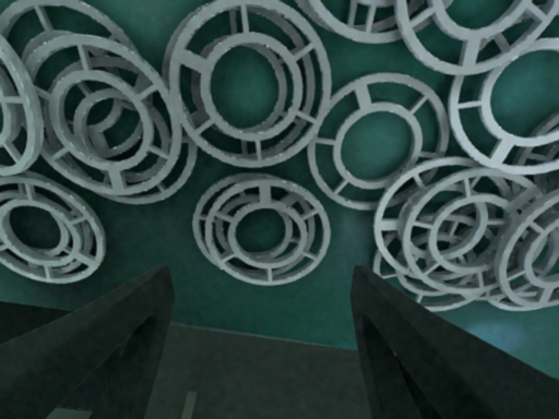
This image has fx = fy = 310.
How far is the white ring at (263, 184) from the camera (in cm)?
12.9
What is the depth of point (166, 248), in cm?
14.3
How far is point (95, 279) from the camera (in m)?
0.151
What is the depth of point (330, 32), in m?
0.102
